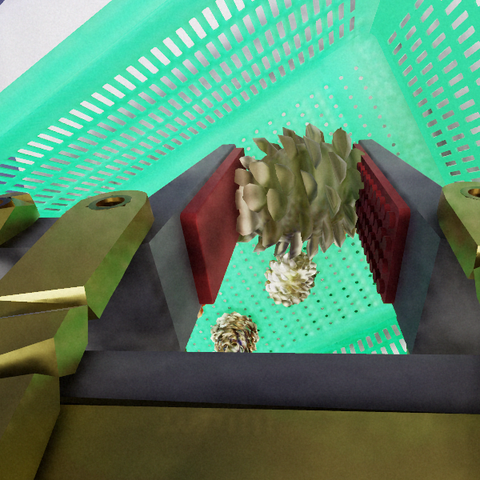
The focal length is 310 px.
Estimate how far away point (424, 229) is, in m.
0.047
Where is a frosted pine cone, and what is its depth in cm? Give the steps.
Position in the image: (298, 270)
Opposite edges: (265, 288), (315, 268)
Apparent span = √((315 - 265)² + (288 - 268)²) = 54 px
Real span ≈ 4.1 cm
Distance from the camera = focal length · real span / apparent span = 310 · 4.1 / 54 = 23.5 cm
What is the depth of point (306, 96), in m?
0.221
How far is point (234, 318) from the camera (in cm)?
25.4
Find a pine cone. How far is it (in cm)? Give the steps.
Position in the image: (323, 203)
Opposite edges: (236, 190), (358, 192)
Apparent span = √((358 - 236)² + (192 - 190)²) = 122 px
Real span ≈ 3.5 cm
Distance from the camera = focal length · real span / apparent span = 310 · 3.5 / 122 = 8.9 cm
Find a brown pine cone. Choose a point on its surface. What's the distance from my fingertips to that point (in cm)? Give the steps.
Where the fingertips would meet: pixel (296, 177), depth ≈ 10.6 cm
Brown pine cone: pixel (244, 330), depth ≈ 24.5 cm
Forward = object depth - fingertip depth = 24.5 - 10.6 = 13.9 cm
Right of the fingertips ≈ -3.5 cm
Down from the fingertips ≈ 8.8 cm
Straight-line distance = √(forward² + right² + down²) = √(13.9² + (-3.5)² + 8.8²) = 16.8 cm
